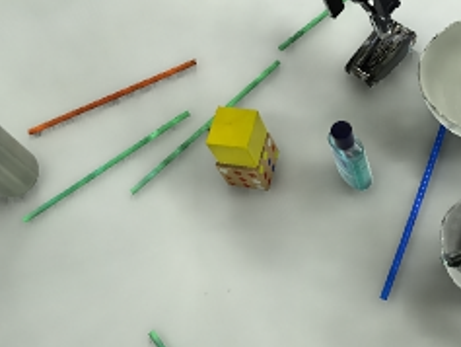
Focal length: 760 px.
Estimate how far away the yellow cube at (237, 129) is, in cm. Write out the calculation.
True size ≈ 6.3 cm
Edges: (233, 163), (241, 109)
Size in the image = sqrt((241 - 233)^2 + (163 - 109)^2) = 55 px
Distance from the camera = focal length * true size / size in the image = 760 * 6.3 / 55 = 87.1 cm
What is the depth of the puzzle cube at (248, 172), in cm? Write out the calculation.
True size ≈ 7.1 cm
Edges: (227, 184), (278, 155)
Size in the image = sqrt((278 - 227)^2 + (184 - 155)^2) = 59 px
Distance from the camera = focal length * true size / size in the image = 760 * 7.1 / 59 = 91.5 cm
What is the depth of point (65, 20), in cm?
112.4
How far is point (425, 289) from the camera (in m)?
0.825
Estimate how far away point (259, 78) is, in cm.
98.8
